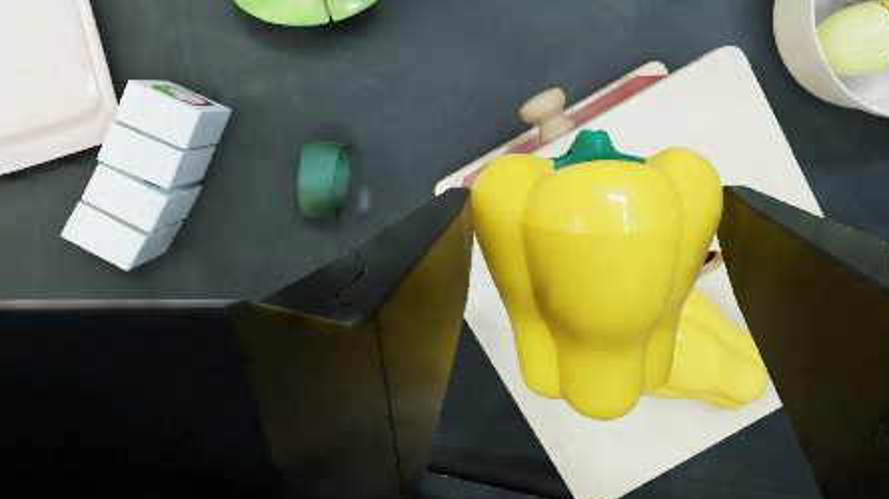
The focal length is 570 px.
Does the bell pepper @ (580, 306) have a width larger than 9cm? True or false? Answer: False.
If I'm looking through this camera, how far away is the bell pepper @ (580, 306), in centimetres? Answer: 9.8
For the log: distance between the bell pepper @ (580, 306) and the white block @ (142, 154), in centimetres? Answer: 27.7
